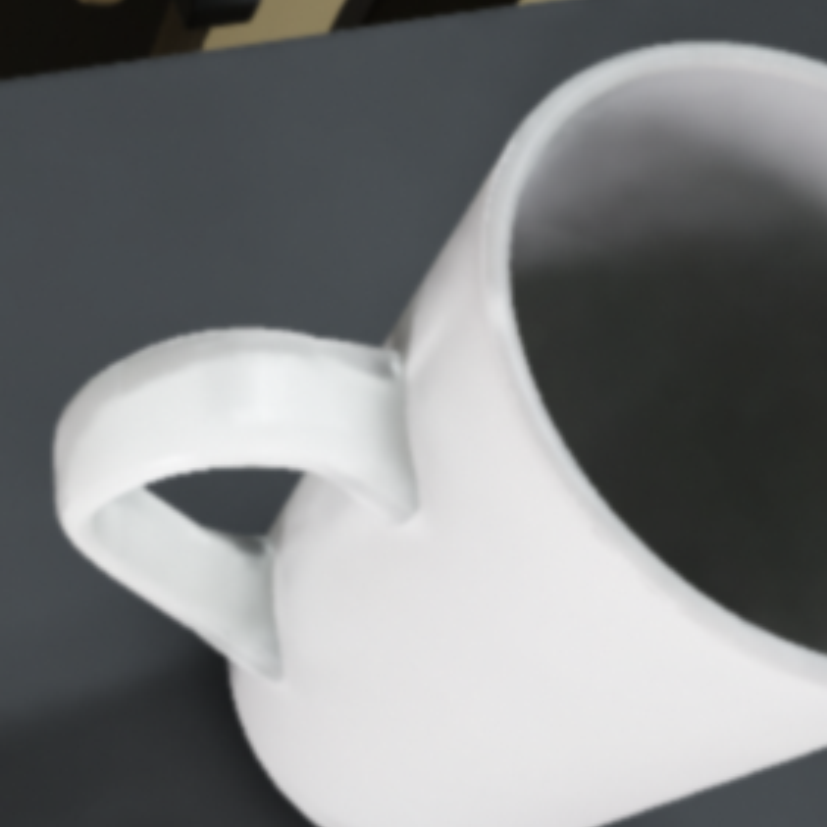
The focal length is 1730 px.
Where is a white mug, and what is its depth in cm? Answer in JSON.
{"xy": [807, 434], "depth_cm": 25.5}
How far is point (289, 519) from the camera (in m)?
0.26
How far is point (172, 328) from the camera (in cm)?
32.1
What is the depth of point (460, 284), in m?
0.20
